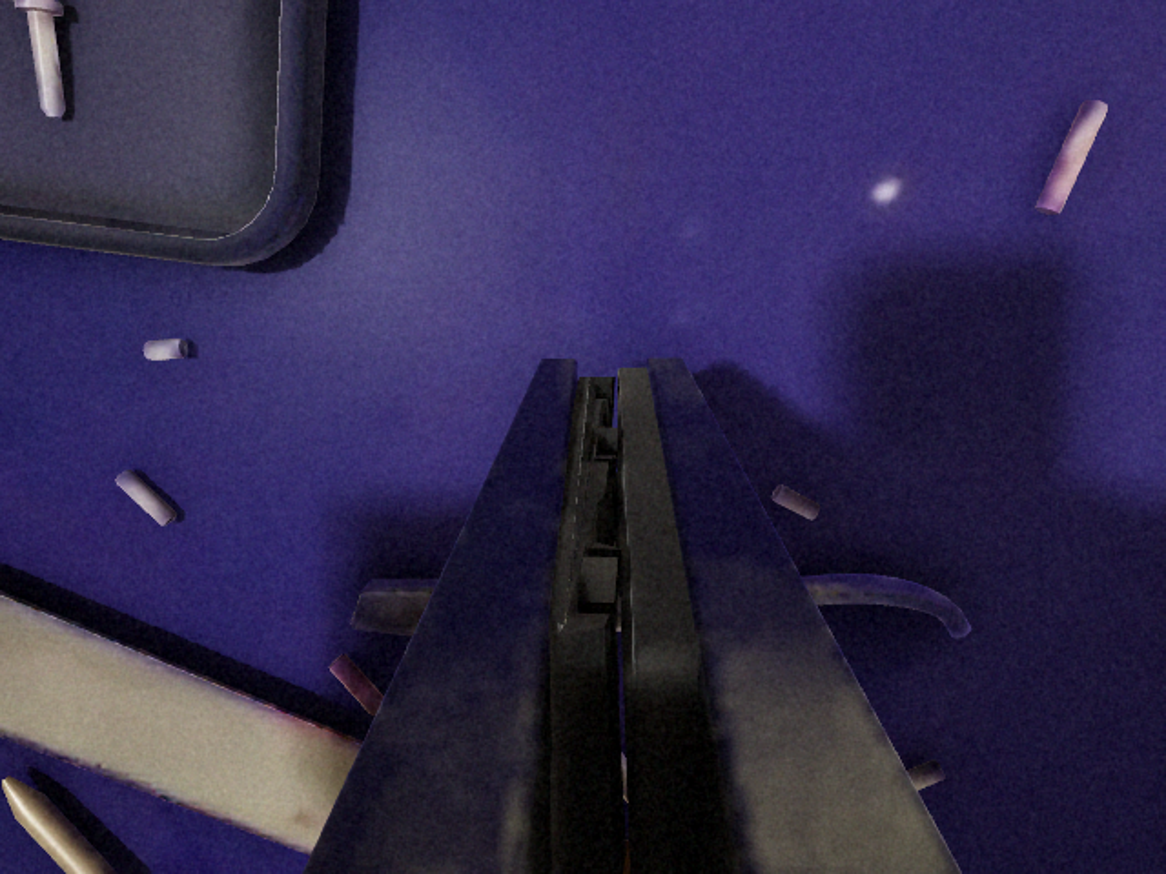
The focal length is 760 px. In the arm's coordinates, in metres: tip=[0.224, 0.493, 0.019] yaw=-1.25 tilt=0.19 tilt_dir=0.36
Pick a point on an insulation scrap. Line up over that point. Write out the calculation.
Insulation scrap: at (1097, 108)
Going straight down, the gripper lands at: (611, 408)
Gap right in the image ≈ 0.063 m
Gap up in the image ≈ 0.039 m
Image right, in the arm's axes = (cos(yaw), sin(yaw)) = (cos(-1.25), sin(-1.25)) = (0.315, -0.949)
Image up, in the arm's axes = (-sin(yaw), cos(yaw)) = (0.949, 0.315)
Move = gap right × image right + gap up × image up = 0.063 × (0.315, -0.949) + 0.039 × (0.949, 0.315) = (0.057, -0.048) m
Goal = tip + move = (0.224, 0.493) + (0.057, -0.048) = (0.281, 0.445) m
Distance to move = √(0.057² + (-0.048)²) = 0.075 m
Already lined up (within 0.02 m)? 0.075 ≥ 0.02, so no
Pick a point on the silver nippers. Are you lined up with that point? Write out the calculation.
Silver nippers: at (820, 589)
Going straight down, the gripper lands at: (611, 408)
Gap right in the image ≈ 0.030 m
Gap up in the image ≈ -0.025 m
Image right, in the arm's axes = (cos(yaw), sin(yaw)) = (cos(-1.25), sin(-1.25)) = (0.315, -0.949)
Image up, in the arm's axes = (-sin(yaw), cos(yaw)) = (0.949, 0.315)
Move = gap right × image right + gap up × image up = 0.030 × (0.315, -0.949) + (-0.025) × (0.949, 0.315) = (-0.014, -0.036) m
Goal = tip + move = (0.224, 0.493) + (-0.014, -0.036) = (0.210, 0.457) m
Distance to move = √((-0.014)² + (-0.036)²) = 0.039 m
Lined up (within 0.02 m)? 0.039 ≥ 0.02, so no
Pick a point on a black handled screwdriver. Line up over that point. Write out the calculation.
Black handled screwdriver: at (50, 827)
Going straight down, the gripper lands at: (611, 408)
Gap right in the image ≈ -0.089 m
Gap up in the image ≈ -0.066 m
Image right, in the arm's axes = (cos(yaw), sin(yaw)) = (cos(-1.25), sin(-1.25)) = (0.315, -0.949)
Image up, in the arm's axes = (-sin(yaw), cos(yaw)) = (0.949, 0.315)
Move = gap right × image right + gap up × image up = -0.089 × (0.315, -0.949) + (-0.066) × (0.949, 0.315) = (-0.091, 0.064) m
Goal = tip + move = (0.224, 0.493) + (-0.091, 0.064) = (0.133, 0.557) m
Distance to move = √((-0.091)² + 0.064²) = 0.111 m
Already lined up (within 0.02 m)? 0.111 ≥ 0.02, so no
